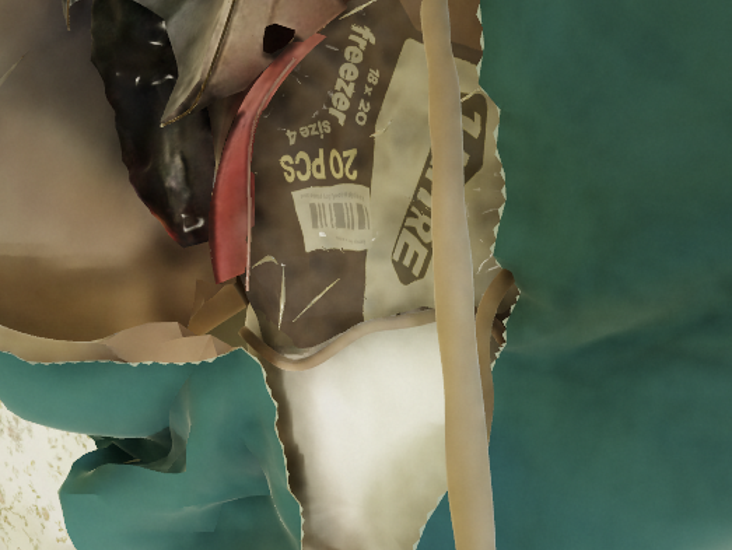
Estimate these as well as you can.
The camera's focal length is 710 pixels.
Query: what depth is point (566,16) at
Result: 10.4 centimeters.
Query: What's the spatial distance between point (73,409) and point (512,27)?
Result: I get 18.6 centimeters.
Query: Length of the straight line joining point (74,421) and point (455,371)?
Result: About 20.2 centimeters apart.
